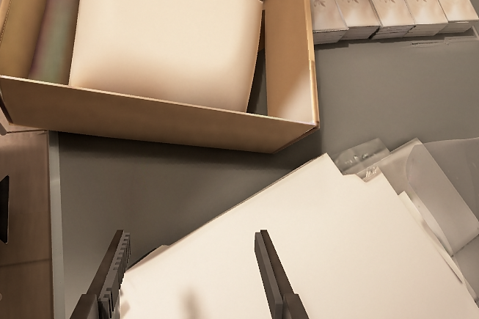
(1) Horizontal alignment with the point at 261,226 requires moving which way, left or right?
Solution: Going by the photo, right.
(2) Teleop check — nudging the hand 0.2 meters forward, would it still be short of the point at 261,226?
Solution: no
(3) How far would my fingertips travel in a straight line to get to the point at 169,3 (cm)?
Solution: Around 23.7 centimeters, I'd say.
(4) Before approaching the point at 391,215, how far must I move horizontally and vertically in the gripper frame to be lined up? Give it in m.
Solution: Move the gripper 0.188 meters to the right and 0.060 meters down.
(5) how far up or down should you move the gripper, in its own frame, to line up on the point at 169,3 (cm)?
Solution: In the end effector's frame, the vertical correction needed to align with the point at 169,3 is 13.4 centimeters up.
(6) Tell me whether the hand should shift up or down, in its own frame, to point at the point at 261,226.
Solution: It's down in the gripper's frame.
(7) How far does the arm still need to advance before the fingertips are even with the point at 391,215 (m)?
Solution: Looks like 0.141 meters.
